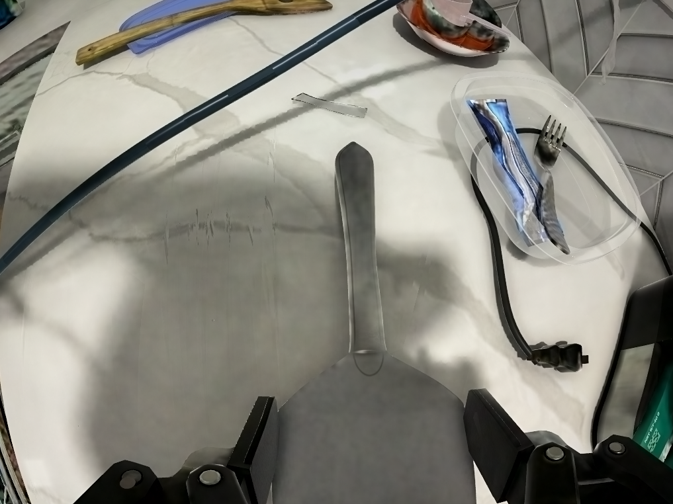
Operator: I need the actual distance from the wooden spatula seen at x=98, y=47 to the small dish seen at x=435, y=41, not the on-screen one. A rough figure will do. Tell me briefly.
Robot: About 36 cm apart.
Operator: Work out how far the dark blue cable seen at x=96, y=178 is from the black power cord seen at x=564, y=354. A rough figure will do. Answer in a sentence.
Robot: My estimate is 31 cm.
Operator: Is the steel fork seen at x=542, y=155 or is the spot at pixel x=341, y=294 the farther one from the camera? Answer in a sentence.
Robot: It would be the steel fork seen at x=542, y=155.
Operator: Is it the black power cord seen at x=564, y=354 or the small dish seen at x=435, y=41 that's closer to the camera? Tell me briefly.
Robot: Should be the black power cord.
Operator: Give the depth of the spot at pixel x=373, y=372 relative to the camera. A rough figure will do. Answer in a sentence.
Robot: The spot at pixel x=373, y=372 sits about 12 cm away.
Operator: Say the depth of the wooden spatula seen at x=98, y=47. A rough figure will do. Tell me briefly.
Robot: Roughly 24 cm from the viewpoint.
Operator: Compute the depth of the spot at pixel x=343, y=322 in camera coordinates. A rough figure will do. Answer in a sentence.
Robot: It's 18 cm away.
